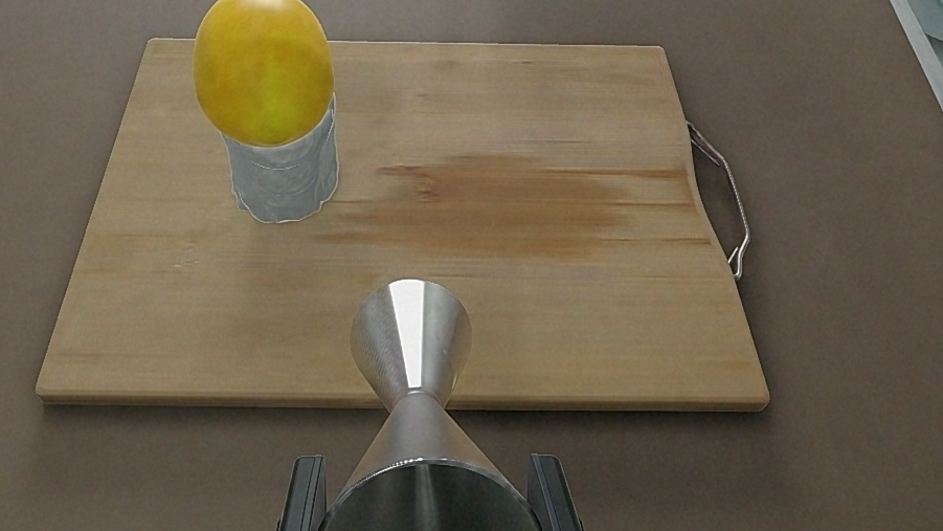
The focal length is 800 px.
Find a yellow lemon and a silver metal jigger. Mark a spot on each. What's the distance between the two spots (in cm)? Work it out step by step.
Yellow lemon: at (265, 36), depth ≈ 34.4 cm
Silver metal jigger: at (419, 469), depth ≈ 21.2 cm
Difference in the image plane ≈ 14.9 cm
Depth difference = 34.4 - 21.2 = 13.2 cm
Straight-line distance = sqrt(difference in the image plane^2 + depth difference^2) = sqrt(14.9^2 + 13.2^2) = 19.9 cm
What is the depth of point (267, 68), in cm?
33.9
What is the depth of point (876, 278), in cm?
42.0
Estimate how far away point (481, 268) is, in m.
0.40
